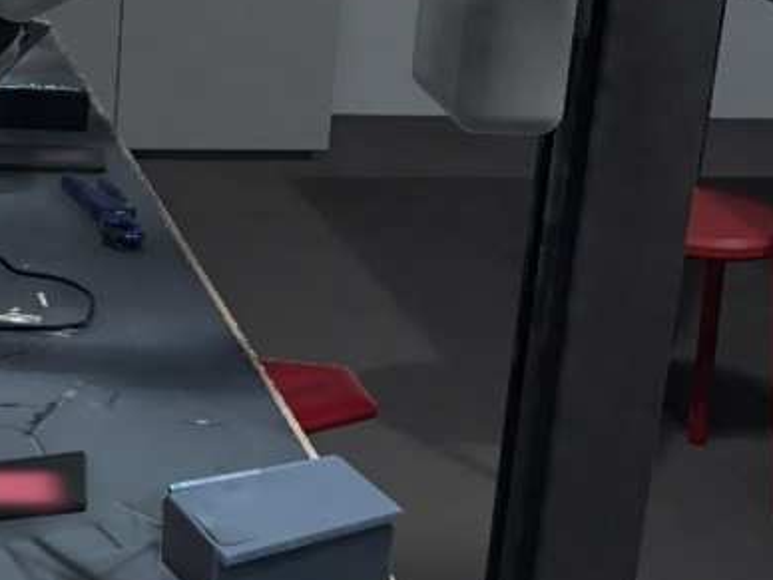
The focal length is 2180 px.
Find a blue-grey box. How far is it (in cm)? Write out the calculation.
Pixel: (228, 529)
Edge pixels: (161, 556), (402, 515)
Apparent span = √((402 − 161)² + (556 − 515)²) = 244 px
Physical span ≈ 15.6 cm
Depth = focal length × physical span / apparent span = 2180 × 15.6 / 244 = 139.4 cm
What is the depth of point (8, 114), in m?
2.332
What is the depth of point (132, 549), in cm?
141.3
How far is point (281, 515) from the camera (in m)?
1.359
